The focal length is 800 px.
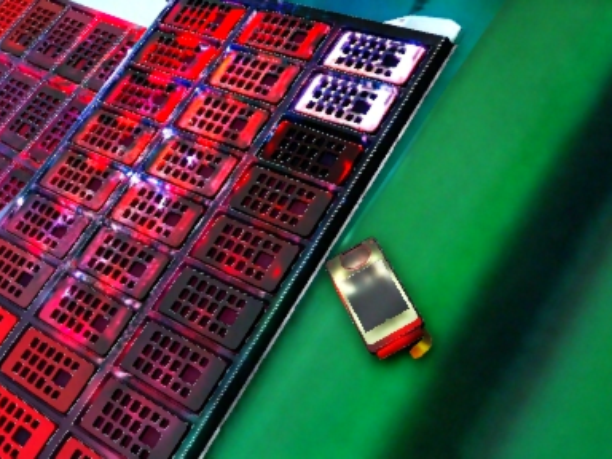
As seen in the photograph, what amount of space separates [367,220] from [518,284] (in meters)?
0.16

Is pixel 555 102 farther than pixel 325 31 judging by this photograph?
No

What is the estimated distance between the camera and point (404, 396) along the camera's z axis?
2.183 ft

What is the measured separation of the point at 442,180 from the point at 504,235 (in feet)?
0.28

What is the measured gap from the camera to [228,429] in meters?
0.70

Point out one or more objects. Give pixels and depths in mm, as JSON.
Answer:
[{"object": "keypad housing", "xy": [246, 137], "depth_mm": 848}]

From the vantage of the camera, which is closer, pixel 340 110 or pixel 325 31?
pixel 340 110

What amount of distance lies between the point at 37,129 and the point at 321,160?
1.566 ft

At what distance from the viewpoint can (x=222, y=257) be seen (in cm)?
78.5

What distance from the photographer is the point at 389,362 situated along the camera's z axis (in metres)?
0.69

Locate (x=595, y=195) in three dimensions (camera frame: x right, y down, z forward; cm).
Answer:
(25.4, -3.0, 70.0)

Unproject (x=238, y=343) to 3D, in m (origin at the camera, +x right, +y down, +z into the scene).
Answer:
(-0.062, 0.104, 0.724)

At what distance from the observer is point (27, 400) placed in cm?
76.9

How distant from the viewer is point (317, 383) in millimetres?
697

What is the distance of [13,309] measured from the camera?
0.83 m

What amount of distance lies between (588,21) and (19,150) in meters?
0.73

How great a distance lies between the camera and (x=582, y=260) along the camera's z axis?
2.208ft

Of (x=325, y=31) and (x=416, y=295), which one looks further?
(x=325, y=31)
